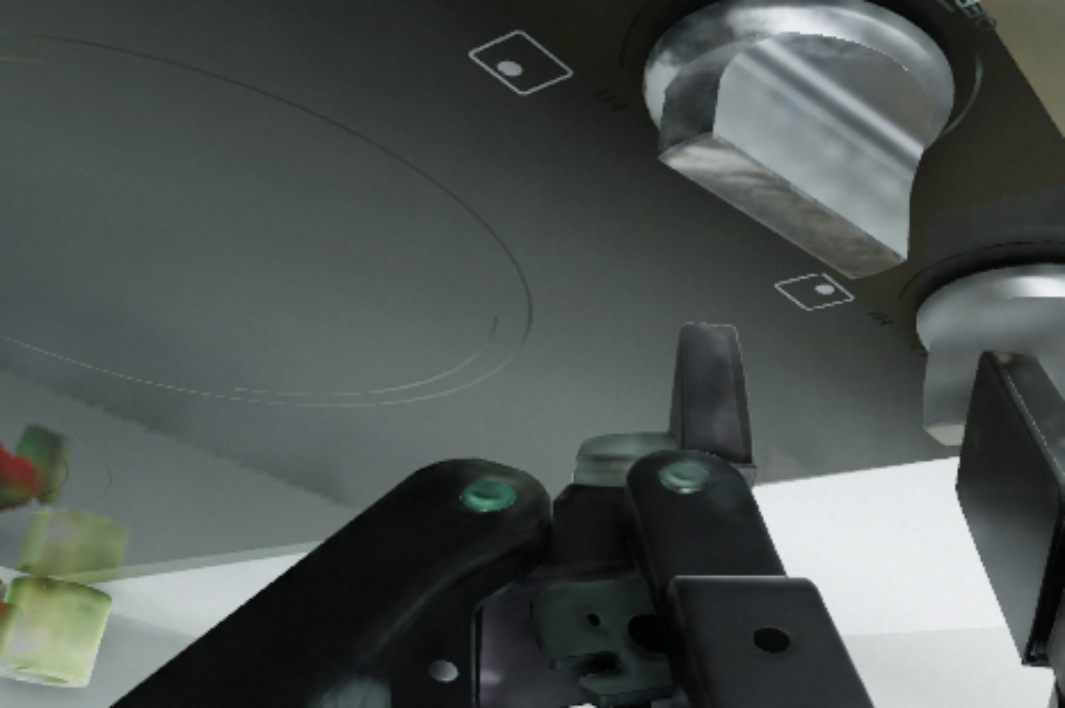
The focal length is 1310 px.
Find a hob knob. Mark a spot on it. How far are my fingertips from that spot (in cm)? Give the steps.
Where the fingertips would meet: pixel (845, 409), depth: about 17.1 cm
Hob knob: pixel (858, 124), depth: about 17.3 cm
Forward = object depth - fingertip depth = 17.3 - 17.1 = 0.2 cm
Right of the fingertips: about 0.2 cm
Down from the fingertips: about -3.7 cm
Straight-line distance = sqrt(forward^2 + right^2 + down^2) = sqrt(0.2^2 + 0.2^2 + (-3.7)^2) = 3.7 cm
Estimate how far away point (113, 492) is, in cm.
40.6
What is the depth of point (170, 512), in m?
0.42
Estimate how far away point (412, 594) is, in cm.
10.3
